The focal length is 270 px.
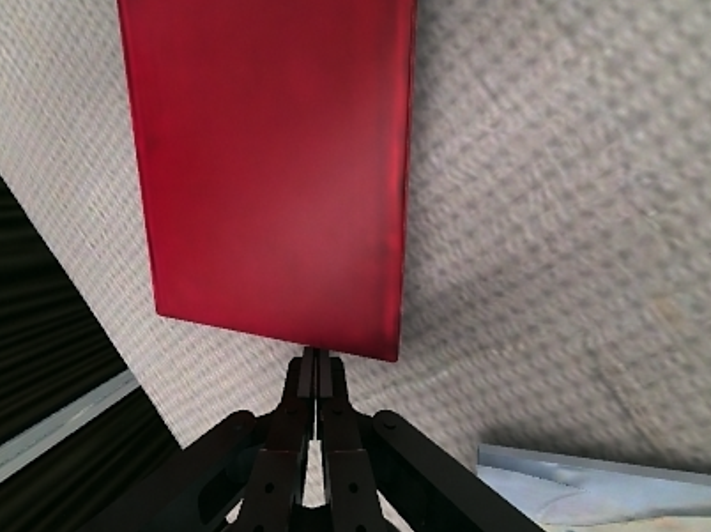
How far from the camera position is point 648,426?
152mm

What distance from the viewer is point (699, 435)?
0.489 feet

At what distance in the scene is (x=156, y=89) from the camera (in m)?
0.120

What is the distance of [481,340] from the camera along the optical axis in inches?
6.23

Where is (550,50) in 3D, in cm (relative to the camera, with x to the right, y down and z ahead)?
(7.9, -9.3, 11.9)

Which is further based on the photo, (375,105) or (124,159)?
(124,159)

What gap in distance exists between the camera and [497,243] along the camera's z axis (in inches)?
5.66

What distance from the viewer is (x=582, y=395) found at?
0.155 meters

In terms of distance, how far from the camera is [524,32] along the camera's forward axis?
0.389ft

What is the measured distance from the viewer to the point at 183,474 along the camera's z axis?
0.249ft

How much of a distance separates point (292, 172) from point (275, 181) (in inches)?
0.40

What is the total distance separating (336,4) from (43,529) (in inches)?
26.11

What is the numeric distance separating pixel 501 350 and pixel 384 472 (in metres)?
0.091

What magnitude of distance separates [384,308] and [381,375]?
7.1cm

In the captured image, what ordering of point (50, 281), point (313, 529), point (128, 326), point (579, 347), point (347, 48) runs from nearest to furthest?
point (313, 529) → point (347, 48) → point (579, 347) → point (128, 326) → point (50, 281)

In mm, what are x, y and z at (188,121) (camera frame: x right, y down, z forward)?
(-90, -77, 121)

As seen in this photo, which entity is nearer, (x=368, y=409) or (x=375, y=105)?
(x=375, y=105)

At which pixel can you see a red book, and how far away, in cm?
(241, 237), 13.1 cm
